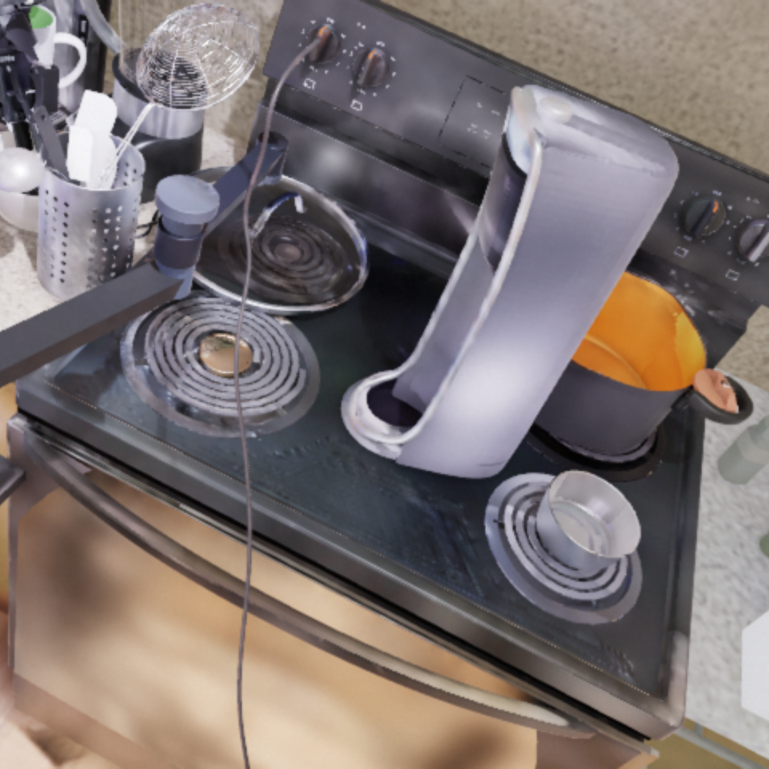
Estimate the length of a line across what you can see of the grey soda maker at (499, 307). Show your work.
Real size ≈ 42.1 cm
Opposite edges: (412, 466), (609, 107)
Apparent size = √((609 - 412)² + (466 - 107)²) = 409 px
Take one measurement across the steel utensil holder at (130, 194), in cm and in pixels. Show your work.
Real size ≈ 11.5 cm
Opposite edges: (38, 220), (137, 224)
Apparent size = √((137 - 38)² + (224 - 220)²) = 99 px
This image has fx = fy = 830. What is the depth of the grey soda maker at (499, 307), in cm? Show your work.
Depth = focal length · real size / apparent size = 830 · 42.1 / 409 = 85.4 cm
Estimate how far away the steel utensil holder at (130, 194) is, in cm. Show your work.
Depth = focal length · real size / apparent size = 830 · 11.5 / 99 = 96.4 cm
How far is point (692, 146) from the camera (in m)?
1.039
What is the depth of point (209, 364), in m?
0.961
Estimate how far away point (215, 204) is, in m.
0.548
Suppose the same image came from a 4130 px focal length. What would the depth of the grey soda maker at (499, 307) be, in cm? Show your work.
Depth = focal length · real size / apparent size = 4130 · 42.1 / 409 = 425.1 cm
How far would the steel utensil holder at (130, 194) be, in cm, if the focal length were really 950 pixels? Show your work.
Depth = focal length · real size / apparent size = 950 · 11.5 / 99 = 110.4 cm
